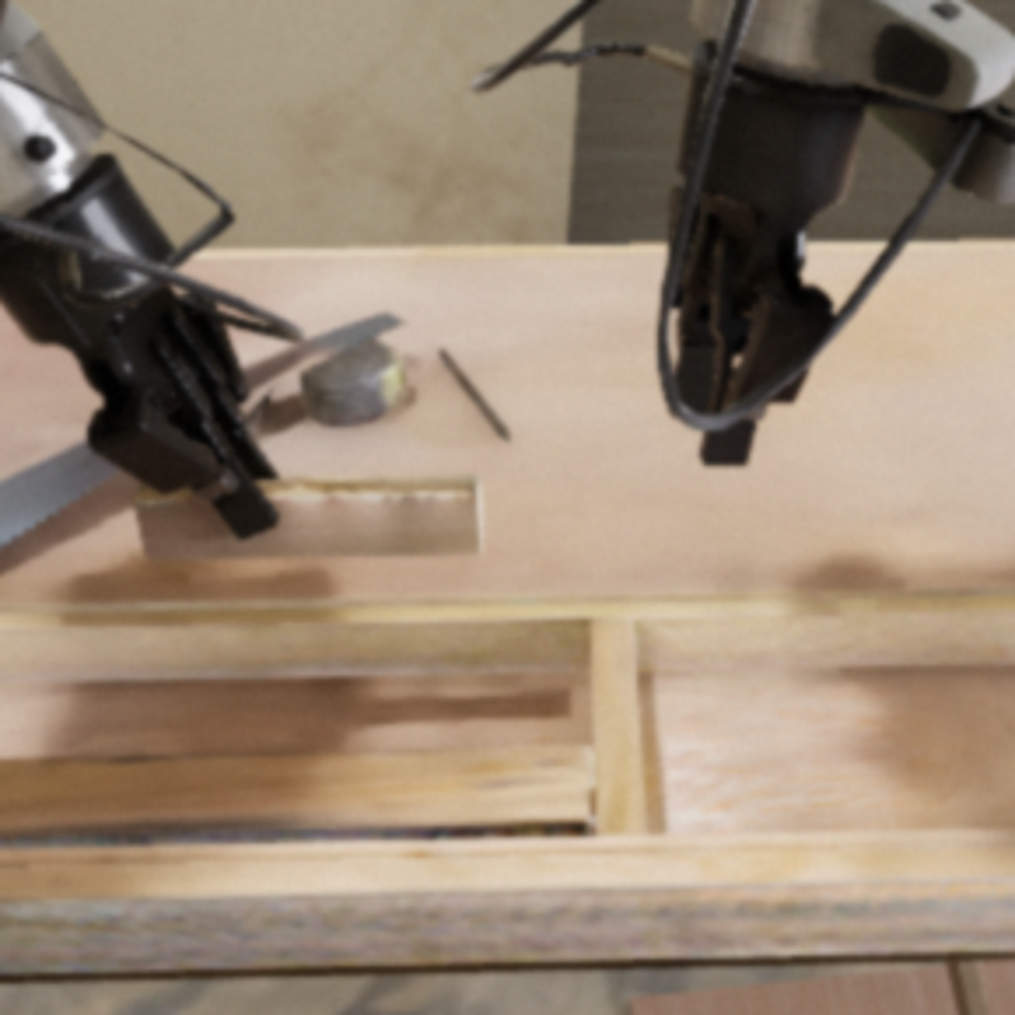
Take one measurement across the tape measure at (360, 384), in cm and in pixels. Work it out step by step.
Real size ≈ 7.1 cm
Opposite edges: (305, 412), (405, 362)
Size in the image = √((405 - 305)² + (412 - 362)²) = 112 px
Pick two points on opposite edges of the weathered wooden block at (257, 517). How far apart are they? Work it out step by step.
Real size ≈ 16.3 cm
Opposite edges: (136, 520), (482, 514)
Size in the image = √((482 - 136)² + (520 - 514)²) = 346 px
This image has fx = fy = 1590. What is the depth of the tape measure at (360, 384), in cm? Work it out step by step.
Depth = focal length × real size / size in the image = 1590 × 7.1 / 112 = 100.8 cm
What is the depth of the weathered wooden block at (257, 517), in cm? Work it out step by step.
Depth = focal length × real size / size in the image = 1590 × 16.3 / 346 = 74.9 cm
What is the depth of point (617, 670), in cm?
81.2
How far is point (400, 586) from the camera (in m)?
0.865
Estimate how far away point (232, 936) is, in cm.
68.7
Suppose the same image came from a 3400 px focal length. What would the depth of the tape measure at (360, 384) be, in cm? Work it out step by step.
Depth = focal length × real size / size in the image = 3400 × 7.1 / 112 = 215.5 cm
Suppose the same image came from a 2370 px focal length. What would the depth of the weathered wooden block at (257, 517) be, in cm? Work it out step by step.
Depth = focal length × real size / size in the image = 2370 × 16.3 / 346 = 111.7 cm
